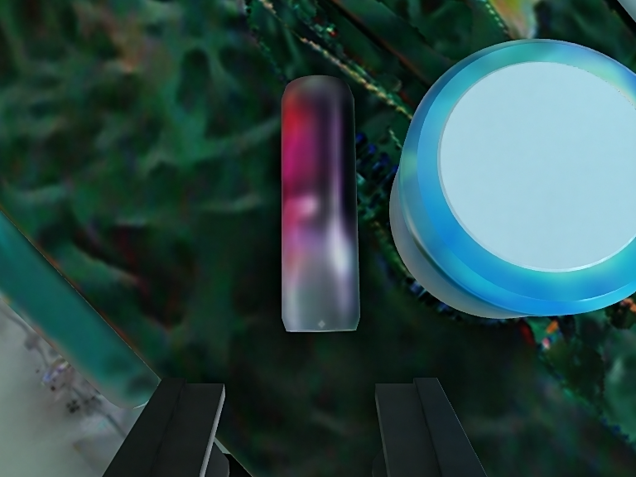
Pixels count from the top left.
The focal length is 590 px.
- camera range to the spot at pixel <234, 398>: 5.6 inches
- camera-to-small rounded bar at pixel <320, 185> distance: 5.2 inches
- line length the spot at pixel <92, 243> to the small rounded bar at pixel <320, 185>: 2.4 inches
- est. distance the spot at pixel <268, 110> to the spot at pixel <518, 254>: 3.1 inches
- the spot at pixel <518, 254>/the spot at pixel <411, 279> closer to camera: the spot at pixel <518, 254>
